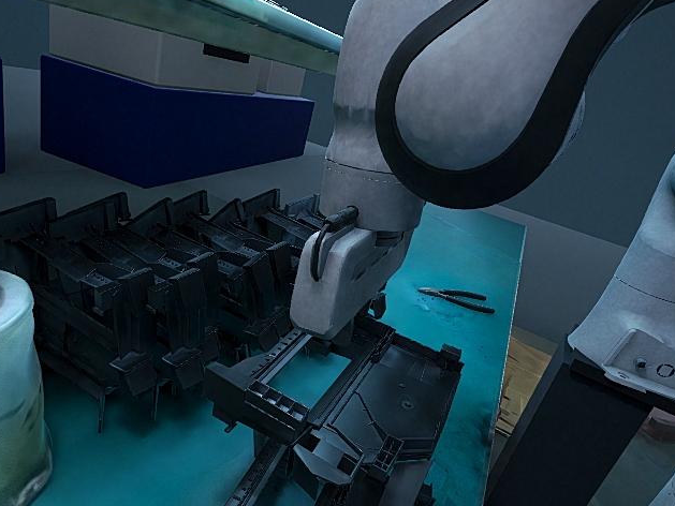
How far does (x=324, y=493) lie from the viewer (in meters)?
0.359

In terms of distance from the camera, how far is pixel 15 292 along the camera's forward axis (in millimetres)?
307

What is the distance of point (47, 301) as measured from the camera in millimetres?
438

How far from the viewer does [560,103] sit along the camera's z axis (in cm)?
21.1

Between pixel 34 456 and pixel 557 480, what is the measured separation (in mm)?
850

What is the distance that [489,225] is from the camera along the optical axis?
1627 mm

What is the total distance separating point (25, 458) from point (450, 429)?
0.431 metres

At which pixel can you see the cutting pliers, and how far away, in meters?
[475, 307], 0.885 meters

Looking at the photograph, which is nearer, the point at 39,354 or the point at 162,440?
the point at 162,440

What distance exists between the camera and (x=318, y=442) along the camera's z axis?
297 millimetres

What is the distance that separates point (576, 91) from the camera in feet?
0.689

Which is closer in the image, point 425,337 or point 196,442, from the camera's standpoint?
point 196,442

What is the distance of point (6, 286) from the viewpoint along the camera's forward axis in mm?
310

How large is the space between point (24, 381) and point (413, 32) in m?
0.343

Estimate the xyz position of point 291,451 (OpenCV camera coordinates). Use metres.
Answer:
(-0.029, 0.125, 0.280)

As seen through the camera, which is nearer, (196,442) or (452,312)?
(196,442)

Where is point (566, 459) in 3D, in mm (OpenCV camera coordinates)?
(406, 369, 822)

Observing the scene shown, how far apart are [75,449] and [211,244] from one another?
0.278 m
